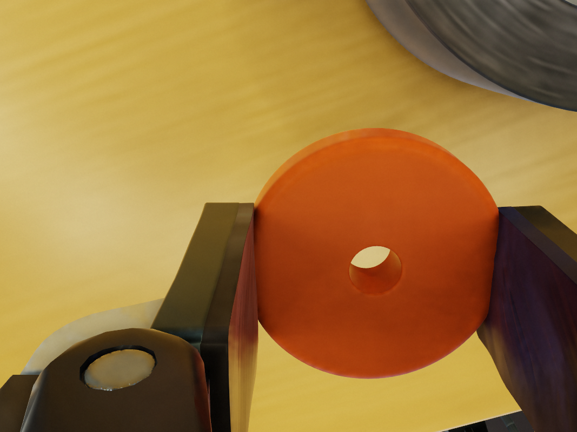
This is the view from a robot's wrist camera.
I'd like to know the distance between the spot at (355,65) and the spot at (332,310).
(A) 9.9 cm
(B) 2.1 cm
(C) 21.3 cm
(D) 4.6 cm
(A)
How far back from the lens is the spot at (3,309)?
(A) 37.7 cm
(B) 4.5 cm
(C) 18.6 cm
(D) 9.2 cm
(C)
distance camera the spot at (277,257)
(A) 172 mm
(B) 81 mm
(B)
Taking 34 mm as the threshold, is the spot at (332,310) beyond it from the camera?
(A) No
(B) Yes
(B)
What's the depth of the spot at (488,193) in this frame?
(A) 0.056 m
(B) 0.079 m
(B)
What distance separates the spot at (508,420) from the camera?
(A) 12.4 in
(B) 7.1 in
(A)
